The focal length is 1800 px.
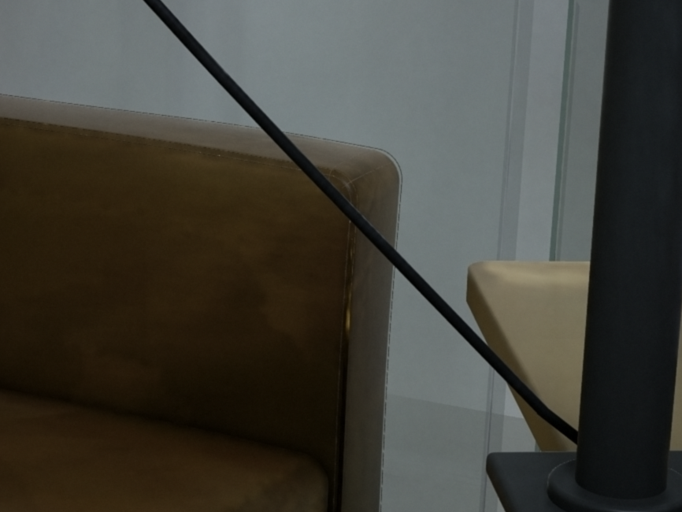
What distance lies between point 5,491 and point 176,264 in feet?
0.869

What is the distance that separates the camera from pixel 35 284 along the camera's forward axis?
1.608m

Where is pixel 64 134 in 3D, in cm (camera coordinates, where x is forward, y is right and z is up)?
(156.1, -24.0, 10.6)

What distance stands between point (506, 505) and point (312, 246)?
2.710ft

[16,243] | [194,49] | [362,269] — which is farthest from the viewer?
[16,243]

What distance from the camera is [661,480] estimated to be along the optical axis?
656mm

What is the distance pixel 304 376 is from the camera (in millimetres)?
1515

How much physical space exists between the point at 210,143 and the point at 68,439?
0.275 m

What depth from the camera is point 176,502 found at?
1.395m

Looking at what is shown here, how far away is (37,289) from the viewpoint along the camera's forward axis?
1.608 meters

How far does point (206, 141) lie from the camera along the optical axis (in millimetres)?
1528

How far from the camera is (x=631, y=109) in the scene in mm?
616

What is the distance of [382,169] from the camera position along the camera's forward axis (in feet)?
4.972

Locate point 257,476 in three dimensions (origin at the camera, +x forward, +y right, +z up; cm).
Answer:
(146.7, -6.8, -18.0)

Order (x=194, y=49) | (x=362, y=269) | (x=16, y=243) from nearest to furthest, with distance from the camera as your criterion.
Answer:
(x=194, y=49)
(x=362, y=269)
(x=16, y=243)

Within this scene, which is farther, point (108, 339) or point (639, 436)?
point (108, 339)

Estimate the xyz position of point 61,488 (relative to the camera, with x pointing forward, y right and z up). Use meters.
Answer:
(1.392, -0.216, -0.180)

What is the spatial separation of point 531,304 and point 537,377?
4.63 inches

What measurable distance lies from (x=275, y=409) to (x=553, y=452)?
838 mm

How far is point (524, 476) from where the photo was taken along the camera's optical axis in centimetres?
68.5

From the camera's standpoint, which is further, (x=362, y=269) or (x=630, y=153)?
(x=362, y=269)

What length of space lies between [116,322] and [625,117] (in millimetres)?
1013

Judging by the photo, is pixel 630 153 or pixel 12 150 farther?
pixel 12 150
